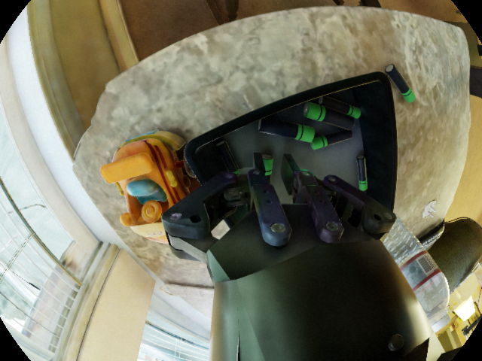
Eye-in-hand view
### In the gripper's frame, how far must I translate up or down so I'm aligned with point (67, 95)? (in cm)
Up: 9.8 centimeters.

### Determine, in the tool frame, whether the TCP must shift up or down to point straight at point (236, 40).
Up.

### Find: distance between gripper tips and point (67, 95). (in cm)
42.0 centimeters.

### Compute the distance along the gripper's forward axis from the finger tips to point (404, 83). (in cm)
0.8 centimeters.

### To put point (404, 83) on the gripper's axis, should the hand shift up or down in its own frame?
Up.

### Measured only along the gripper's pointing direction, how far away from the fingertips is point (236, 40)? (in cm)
2.0 centimeters.

